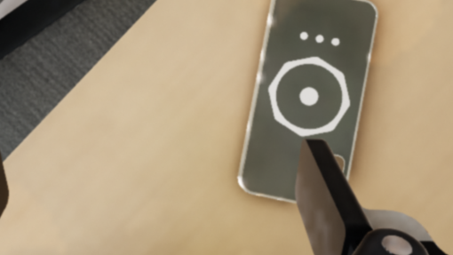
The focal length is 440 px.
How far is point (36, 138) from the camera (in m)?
0.321
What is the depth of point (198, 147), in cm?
31.7
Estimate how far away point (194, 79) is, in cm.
31.9
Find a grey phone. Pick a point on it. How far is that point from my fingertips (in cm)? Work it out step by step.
Where the fingertips would meet: at (152, 143), depth ≈ 14.0 cm
Grey phone: at (299, 65), depth ≈ 30.6 cm
Forward = object depth - fingertip depth = 30.6 - 14.0 = 16.6 cm
Right of the fingertips ≈ 9.1 cm
Down from the fingertips ≈ -3.8 cm
Total distance = sqrt(forward^2 + right^2 + down^2) = sqrt(16.6^2 + 9.1^2 + (-3.8)^2) = 19.3 cm
